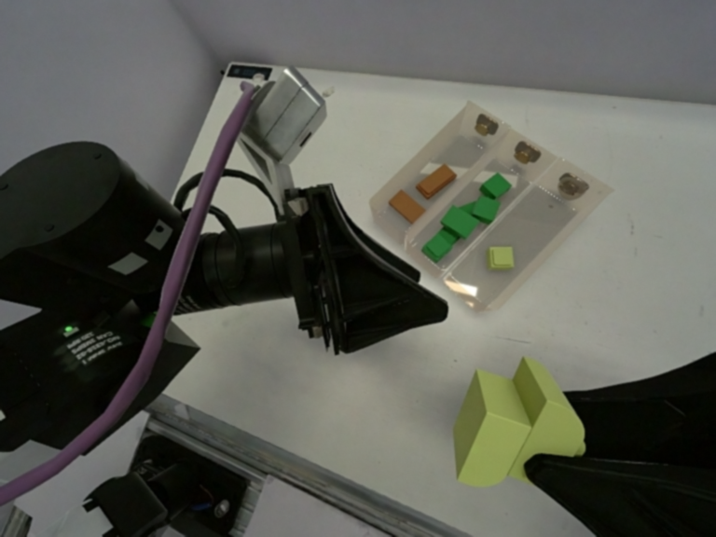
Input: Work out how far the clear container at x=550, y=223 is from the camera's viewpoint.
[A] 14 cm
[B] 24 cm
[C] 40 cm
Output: C
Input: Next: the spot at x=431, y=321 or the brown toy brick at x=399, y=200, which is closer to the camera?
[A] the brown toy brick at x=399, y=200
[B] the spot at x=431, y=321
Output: B
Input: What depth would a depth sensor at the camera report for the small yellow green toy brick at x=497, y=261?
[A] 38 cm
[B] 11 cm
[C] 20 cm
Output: A
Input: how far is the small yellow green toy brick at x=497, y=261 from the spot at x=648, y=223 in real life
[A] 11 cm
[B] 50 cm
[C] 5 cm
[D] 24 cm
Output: D
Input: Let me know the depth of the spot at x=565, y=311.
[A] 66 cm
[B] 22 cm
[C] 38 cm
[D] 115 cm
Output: C
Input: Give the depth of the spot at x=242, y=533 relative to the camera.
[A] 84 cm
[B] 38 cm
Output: B
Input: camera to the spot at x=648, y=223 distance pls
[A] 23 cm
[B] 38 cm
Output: B
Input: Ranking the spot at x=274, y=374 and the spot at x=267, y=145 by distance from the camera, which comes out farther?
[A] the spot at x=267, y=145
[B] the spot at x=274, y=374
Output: B
